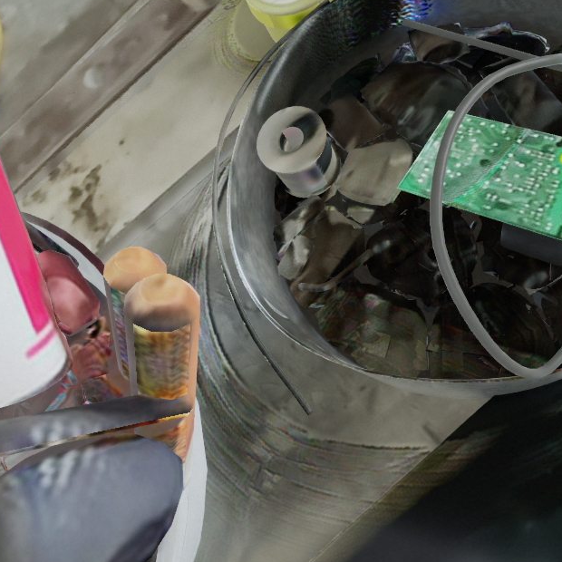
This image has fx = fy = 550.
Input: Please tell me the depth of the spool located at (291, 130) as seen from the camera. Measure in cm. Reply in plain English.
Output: Depth: 37.0 centimetres.
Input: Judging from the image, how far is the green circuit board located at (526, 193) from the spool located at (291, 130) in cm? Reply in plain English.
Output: Approximately 16.0 centimetres.
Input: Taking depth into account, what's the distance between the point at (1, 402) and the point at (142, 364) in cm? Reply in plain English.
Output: I'd say 11.2 centimetres.
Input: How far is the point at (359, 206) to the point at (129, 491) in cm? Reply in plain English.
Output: It's about 26.3 centimetres.
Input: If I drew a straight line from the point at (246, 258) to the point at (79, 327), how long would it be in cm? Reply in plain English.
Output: Looks like 12.3 centimetres.
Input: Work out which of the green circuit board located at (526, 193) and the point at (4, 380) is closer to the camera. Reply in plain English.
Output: The point at (4, 380), it seems.
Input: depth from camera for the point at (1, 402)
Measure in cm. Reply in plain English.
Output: Maybe 23.7 centimetres.
